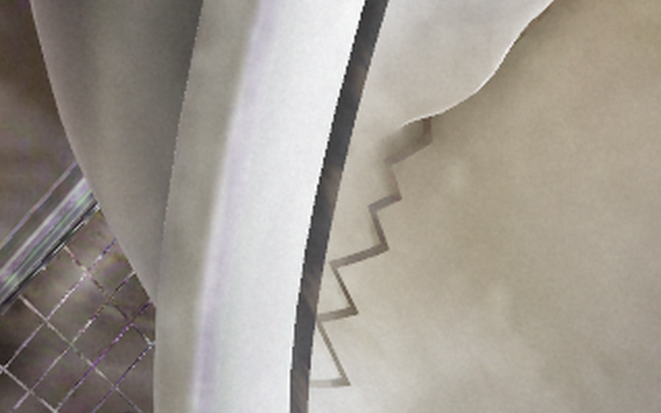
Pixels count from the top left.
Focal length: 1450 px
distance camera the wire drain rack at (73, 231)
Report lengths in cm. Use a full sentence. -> In camera coordinates, the wire drain rack at (73, 231) has a depth of 34 cm.
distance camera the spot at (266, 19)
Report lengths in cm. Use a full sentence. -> In camera coordinates, the spot at (266, 19) has a depth of 12 cm.
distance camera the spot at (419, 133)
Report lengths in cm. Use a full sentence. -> In camera coordinates, the spot at (419, 133) has a depth of 37 cm.
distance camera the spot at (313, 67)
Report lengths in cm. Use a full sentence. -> In camera coordinates, the spot at (313, 67) has a depth of 12 cm.
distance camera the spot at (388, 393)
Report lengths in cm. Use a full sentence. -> In camera coordinates, the spot at (388, 393) has a depth of 31 cm.
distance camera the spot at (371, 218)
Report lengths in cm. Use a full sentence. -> In camera coordinates, the spot at (371, 218) has a depth of 35 cm.
